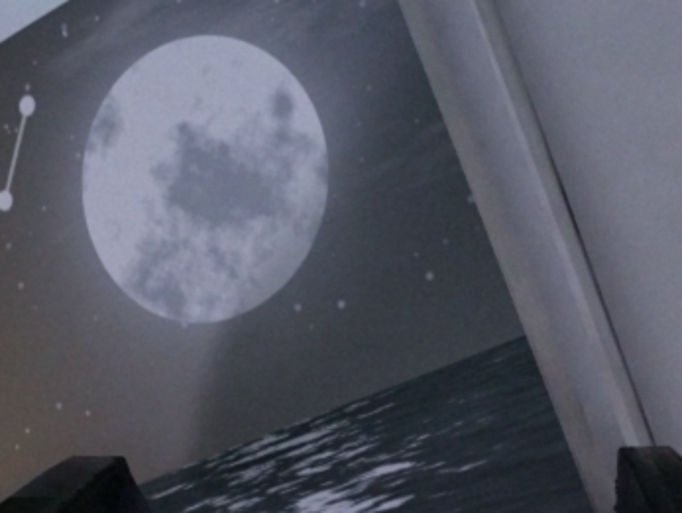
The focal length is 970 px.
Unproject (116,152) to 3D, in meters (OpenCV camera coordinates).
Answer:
(-0.030, -0.014, 0.135)

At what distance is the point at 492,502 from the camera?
4.39 inches

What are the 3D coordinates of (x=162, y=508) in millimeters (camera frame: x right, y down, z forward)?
(-22, 32, 132)

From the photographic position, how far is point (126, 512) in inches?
4.53

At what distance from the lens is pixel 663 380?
0.437 feet

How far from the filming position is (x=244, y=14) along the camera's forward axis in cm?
12.5

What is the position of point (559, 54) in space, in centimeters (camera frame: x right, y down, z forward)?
(3.2, -3.0, 14.0)

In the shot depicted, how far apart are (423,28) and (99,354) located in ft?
0.201

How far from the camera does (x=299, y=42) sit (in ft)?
0.400

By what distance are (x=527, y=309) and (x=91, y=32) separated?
0.071 meters

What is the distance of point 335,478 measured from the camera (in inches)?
4.74

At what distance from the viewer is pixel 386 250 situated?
0.117 metres

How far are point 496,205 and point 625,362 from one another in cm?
3.1

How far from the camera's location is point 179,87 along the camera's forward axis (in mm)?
130

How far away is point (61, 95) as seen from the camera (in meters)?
0.139

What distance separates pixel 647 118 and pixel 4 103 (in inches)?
3.60
